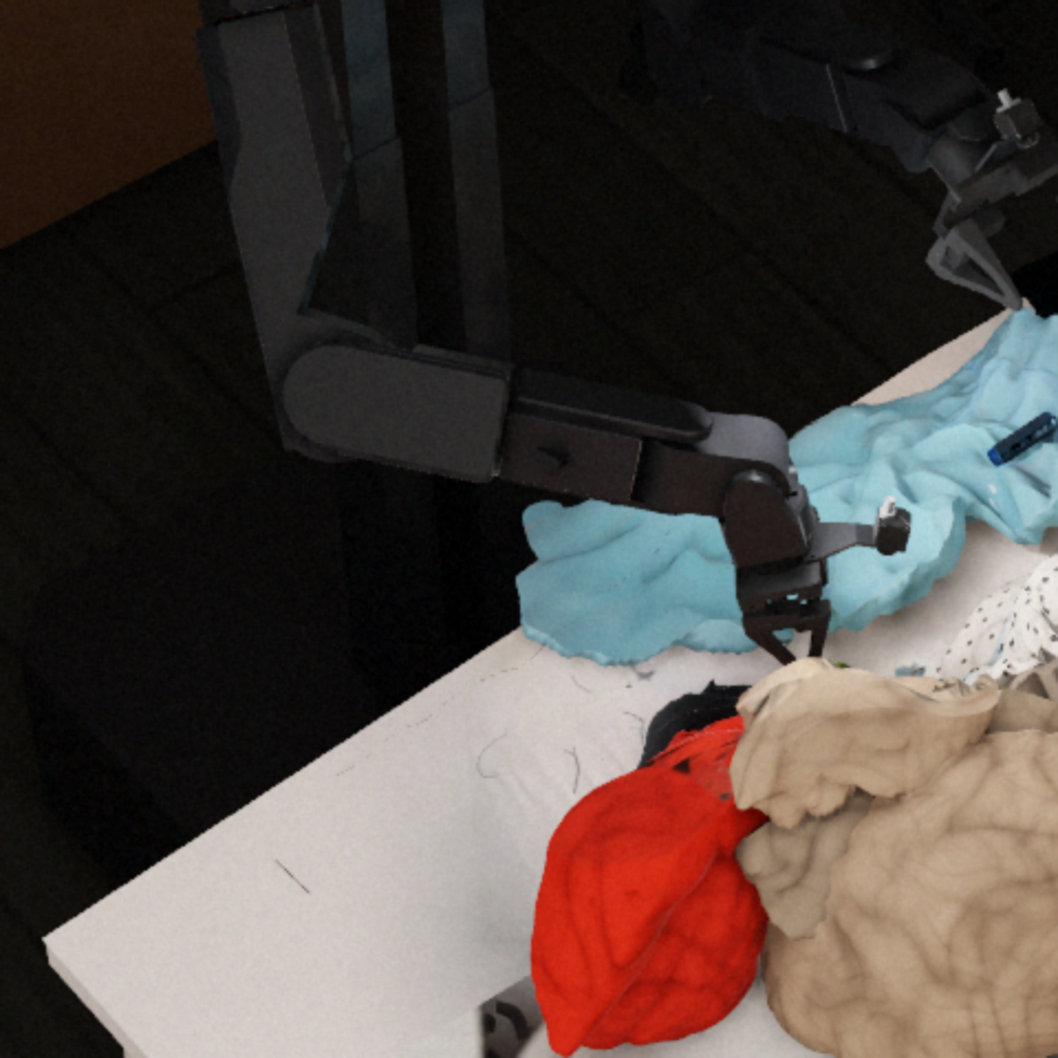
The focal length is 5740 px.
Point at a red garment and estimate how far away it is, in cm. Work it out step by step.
Position in the image: (684, 935)
Edge pixels: (650, 760), (650, 1044)
Apparent size = 1044 − 760 = 284 px
Physical size ≈ 21.3 cm
Depth = focal length × physical size / apparent size = 5740 × 21.3 / 284 = 430.5 cm
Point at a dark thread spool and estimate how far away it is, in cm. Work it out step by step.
Position in the image: (1037, 428)
Edge pixels: (990, 460), (1055, 417)
Apparent size = √((1055 − 990)² + (460 − 417)²) = 78 px
Physical size ≈ 6.3 cm
Depth = focal length × physical size / apparent size = 5740 × 6.3 / 78 = 463.6 cm
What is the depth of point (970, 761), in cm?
422.6
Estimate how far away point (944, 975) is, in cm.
418.1
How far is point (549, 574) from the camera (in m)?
4.578
